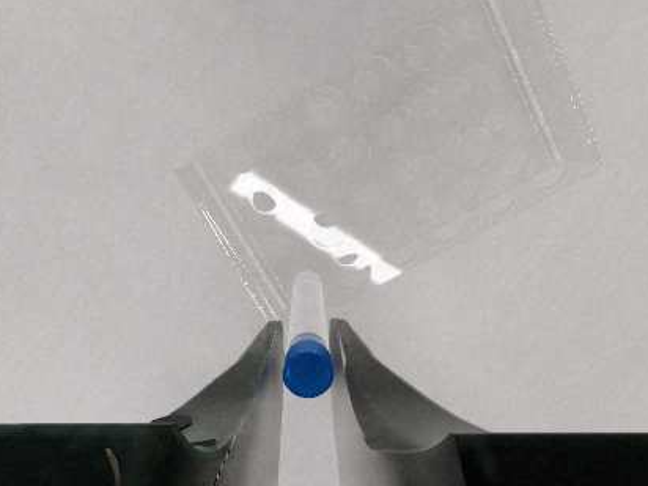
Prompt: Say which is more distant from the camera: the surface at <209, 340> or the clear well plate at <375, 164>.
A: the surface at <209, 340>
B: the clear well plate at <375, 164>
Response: A

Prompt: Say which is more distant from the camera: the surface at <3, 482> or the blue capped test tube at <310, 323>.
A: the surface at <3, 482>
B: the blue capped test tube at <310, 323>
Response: B

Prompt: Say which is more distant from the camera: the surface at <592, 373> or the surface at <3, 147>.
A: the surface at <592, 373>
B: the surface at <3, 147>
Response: A

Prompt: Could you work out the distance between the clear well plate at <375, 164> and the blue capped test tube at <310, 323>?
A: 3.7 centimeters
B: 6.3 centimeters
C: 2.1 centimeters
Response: B

